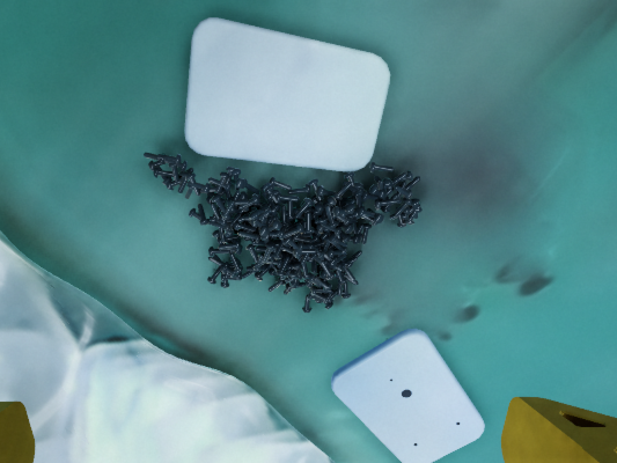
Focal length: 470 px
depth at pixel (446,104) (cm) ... 17
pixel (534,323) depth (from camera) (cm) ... 21
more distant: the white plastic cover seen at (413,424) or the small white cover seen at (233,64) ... white plastic cover
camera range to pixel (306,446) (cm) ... 22
